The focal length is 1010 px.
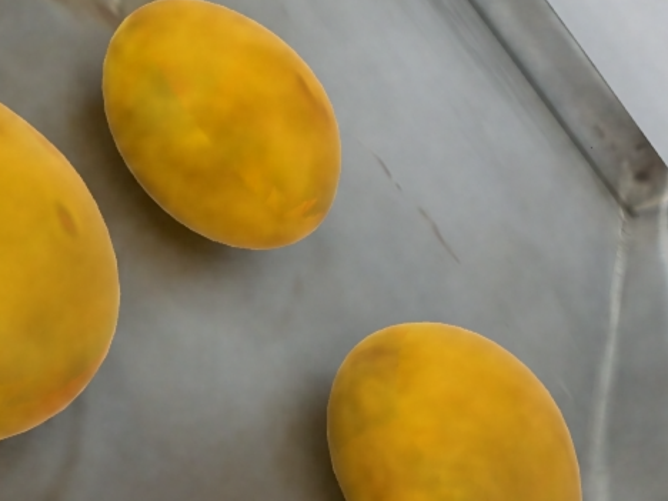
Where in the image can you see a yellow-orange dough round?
(461, 413)

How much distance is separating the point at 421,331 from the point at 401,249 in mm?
101

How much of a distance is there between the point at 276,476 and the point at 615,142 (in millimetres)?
445

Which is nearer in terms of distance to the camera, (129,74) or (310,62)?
(129,74)

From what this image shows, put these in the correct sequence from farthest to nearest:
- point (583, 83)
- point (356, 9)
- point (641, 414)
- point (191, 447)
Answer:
point (583, 83) > point (356, 9) > point (641, 414) > point (191, 447)

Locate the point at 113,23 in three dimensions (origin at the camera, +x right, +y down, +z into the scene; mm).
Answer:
(-61, -63, 275)

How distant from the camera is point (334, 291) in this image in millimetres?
292

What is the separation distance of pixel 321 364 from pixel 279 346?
0.65 inches

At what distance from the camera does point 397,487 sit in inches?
8.77

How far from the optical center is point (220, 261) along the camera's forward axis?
10.00 inches

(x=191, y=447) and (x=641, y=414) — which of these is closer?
(x=191, y=447)

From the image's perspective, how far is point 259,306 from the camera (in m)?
0.257

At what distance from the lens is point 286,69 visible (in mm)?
240

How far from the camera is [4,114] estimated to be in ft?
0.527

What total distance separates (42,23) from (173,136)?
5.4 cm

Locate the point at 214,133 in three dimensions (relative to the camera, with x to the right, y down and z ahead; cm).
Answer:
(-2.7, -2.6, 22.5)

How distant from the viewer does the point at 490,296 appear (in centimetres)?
38.1

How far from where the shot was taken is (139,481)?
0.192m
